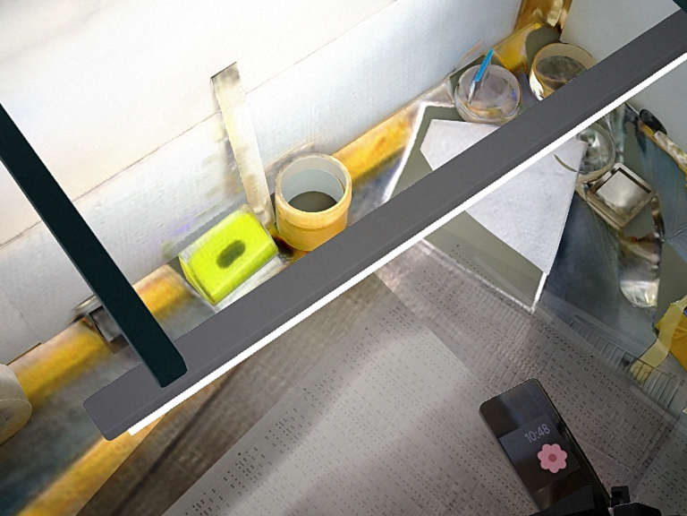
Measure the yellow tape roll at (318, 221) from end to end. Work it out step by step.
Actual size: about 8.6 cm
Endpoints: (274, 191), (351, 191)
Size in the image = 351 - 274 = 77 px
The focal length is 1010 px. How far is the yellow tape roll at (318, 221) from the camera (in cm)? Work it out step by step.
Distance from the camera = focal length * actual size / size in the image = 1010 * 8.6 / 77 = 112.8 cm
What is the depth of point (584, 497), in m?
0.83
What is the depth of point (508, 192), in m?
1.21
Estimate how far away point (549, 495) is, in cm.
104.5
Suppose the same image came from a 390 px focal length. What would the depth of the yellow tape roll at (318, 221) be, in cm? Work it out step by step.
Distance from the camera = focal length * actual size / size in the image = 390 * 8.6 / 77 = 43.6 cm
